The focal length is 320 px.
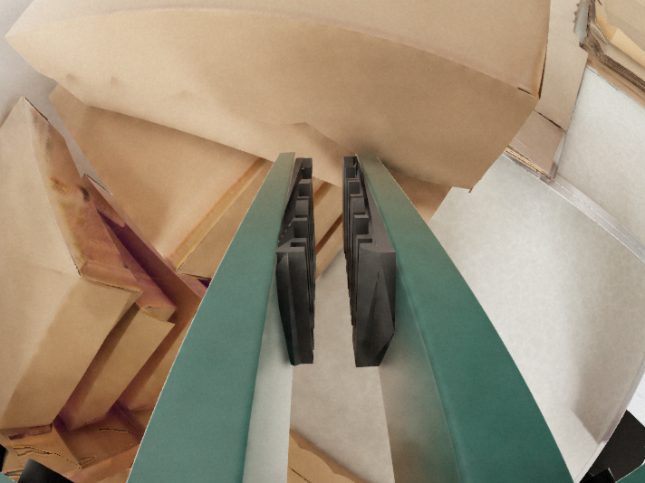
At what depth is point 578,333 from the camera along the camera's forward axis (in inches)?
10.47

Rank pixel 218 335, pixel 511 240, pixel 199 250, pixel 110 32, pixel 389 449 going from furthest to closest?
pixel 511 240, pixel 389 449, pixel 199 250, pixel 110 32, pixel 218 335

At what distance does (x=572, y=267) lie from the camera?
28.4cm

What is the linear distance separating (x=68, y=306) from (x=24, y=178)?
80 mm

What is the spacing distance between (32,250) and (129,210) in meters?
0.049

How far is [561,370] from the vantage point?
0.858 feet

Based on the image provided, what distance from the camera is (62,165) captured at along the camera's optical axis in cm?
14.2

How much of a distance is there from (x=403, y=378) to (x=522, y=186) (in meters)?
0.366

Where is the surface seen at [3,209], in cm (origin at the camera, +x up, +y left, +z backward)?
(1.5, 16.1, -10.5)

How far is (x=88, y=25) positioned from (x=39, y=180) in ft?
0.275

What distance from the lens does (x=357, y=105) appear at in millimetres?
56

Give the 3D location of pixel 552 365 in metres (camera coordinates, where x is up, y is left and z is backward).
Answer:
(-0.134, -0.245, -0.265)

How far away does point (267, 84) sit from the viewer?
62mm

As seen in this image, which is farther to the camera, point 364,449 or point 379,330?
point 364,449

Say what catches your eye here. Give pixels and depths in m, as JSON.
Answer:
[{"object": "small flattened box", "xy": [638, 94], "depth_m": 0.297}]

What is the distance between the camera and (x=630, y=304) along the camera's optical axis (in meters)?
0.254

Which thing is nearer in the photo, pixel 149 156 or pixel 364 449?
pixel 149 156

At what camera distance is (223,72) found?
64 millimetres
